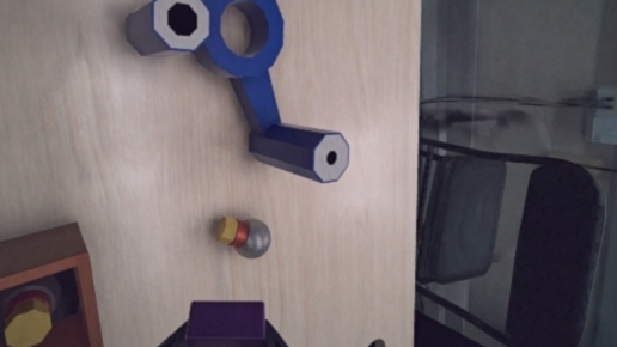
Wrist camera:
Estimate the left/right move needed to align the gripper with the silver ball at <252, 230>. Answer in mm. Answer in a sentence.
I need to move sideways to line up with the silver ball at <252, 230>, and the move is 6 mm to the right.
how far is the yellow octagonal block at <35, 322> off the gripper centerline, left or right (mm)? Answer in a sentence.
The side-to-side move that centers the gripper on the yellow octagonal block at <35, 322> is 109 mm to the left.
What is the projected distance from the fingertips to the silver ball at <252, 230> along the approach direction (mm)? Answer in a sentence.
The along-axis distance from the fingertips to the silver ball at <252, 230> works out to 161 mm.
